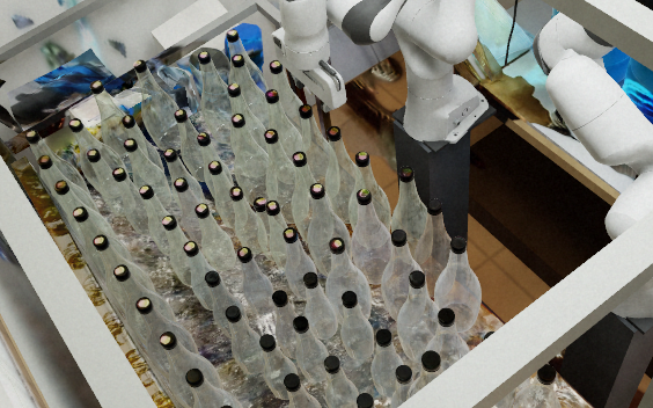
The actual distance between the spot at (604, 283) and the bottle at (211, 245) is close to 1.20 metres.
Of the bottle at (211, 245) and the spot at (604, 48), the one sitting further away is the bottle at (211, 245).
The distance from the camera to the spot at (618, 213) comes out to 1.39 metres.
Comparing the spot at (76, 275) with the spot at (604, 283), the nearer to the camera is the spot at (604, 283).
The camera sees the spot at (5, 220) at a depth of 0.80 metres.
The distance from the spot at (604, 48) to the spot at (298, 326) is 0.74 metres.
The spot at (298, 326) has a depth from the camera of 1.50 metres.
The spot at (294, 43) lies at roughly 1.53 metres from the camera.
